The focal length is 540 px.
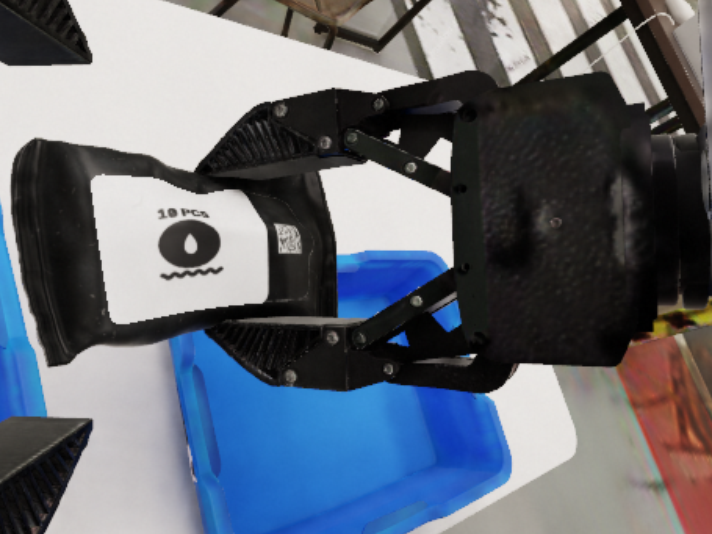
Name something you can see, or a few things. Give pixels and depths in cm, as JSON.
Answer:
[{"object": "black package", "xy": [155, 246], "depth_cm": 19.6}]

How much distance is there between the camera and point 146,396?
41.0cm

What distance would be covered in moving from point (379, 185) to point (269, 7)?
1522 mm

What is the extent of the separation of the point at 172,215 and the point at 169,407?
0.27 metres

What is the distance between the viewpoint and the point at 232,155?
224 millimetres

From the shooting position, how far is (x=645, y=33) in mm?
1221

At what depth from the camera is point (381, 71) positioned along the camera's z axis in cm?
80.0

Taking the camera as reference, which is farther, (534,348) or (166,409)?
(166,409)

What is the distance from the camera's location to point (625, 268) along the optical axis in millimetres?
146

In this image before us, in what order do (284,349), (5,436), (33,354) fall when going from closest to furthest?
(5,436)
(284,349)
(33,354)

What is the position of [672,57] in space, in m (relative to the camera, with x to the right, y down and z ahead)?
(0.651, -0.436, 1.180)

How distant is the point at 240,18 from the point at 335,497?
1.72 meters

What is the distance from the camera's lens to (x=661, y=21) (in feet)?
3.95

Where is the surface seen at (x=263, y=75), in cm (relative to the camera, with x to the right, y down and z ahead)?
(-11.1, -22.5, 63.2)

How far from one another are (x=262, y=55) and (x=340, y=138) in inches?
19.89

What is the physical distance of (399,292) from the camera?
612mm

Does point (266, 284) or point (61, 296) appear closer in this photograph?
point (61, 296)

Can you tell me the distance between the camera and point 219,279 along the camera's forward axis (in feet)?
0.69
